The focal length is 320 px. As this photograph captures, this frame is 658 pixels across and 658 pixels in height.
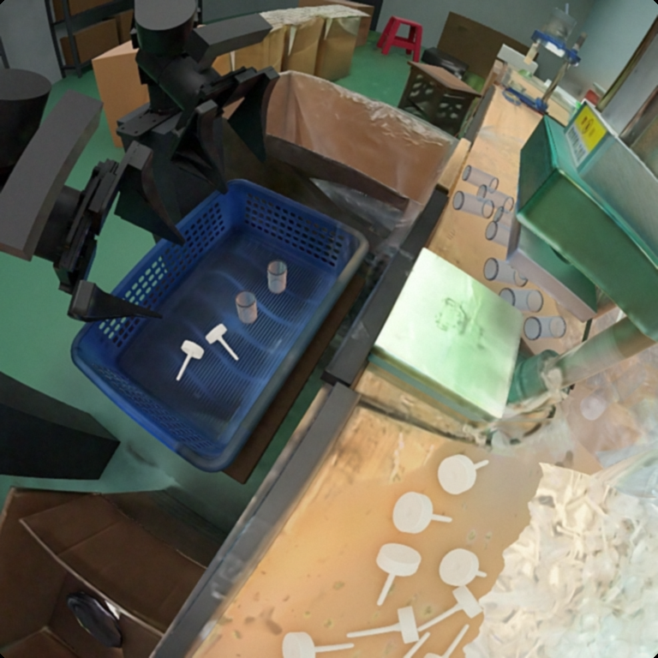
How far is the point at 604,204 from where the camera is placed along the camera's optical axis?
0.092 metres

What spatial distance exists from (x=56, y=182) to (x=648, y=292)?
0.297 metres

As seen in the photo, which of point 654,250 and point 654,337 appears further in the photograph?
point 654,337

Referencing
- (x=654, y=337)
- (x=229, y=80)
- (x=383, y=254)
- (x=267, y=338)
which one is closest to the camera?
(x=654, y=337)

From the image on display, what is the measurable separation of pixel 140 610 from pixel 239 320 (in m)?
0.433

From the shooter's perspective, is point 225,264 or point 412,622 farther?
point 225,264

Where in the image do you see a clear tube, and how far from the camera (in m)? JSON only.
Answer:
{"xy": [280, 277], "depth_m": 0.484}

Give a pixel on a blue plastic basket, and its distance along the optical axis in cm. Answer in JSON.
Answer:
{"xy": [219, 385], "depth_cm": 44.3}

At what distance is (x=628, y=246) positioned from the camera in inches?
3.71

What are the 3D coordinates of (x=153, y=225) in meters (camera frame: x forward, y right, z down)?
(0.249, -0.159, -0.094)

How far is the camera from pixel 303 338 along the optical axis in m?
0.394

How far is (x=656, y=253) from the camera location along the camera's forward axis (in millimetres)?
91

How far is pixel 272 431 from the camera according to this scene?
16.93 inches

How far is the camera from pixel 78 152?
0.382 ft

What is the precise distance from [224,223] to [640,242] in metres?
0.583

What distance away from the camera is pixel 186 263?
499mm

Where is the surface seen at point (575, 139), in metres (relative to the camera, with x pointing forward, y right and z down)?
(0.109, 0.127, -0.098)

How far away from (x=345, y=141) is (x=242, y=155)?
0.358 meters

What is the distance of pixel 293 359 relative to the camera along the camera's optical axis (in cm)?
38.0
